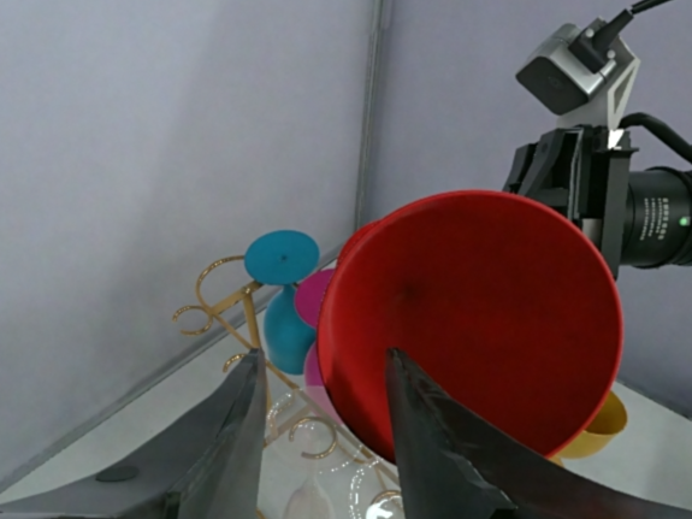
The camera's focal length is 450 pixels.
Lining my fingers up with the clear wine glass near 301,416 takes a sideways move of 0.010 m left.
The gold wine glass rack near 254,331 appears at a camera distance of 0.465 m.
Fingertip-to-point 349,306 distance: 0.063 m.
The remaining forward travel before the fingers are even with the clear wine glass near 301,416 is 0.061 m.
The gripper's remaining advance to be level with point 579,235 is 0.012 m.
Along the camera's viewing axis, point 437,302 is 0.221 m out.
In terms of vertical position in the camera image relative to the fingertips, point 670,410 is further down.
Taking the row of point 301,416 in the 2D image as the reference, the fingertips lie above it.
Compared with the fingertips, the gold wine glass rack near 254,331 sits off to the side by 0.062 m left.
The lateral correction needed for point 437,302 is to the right.
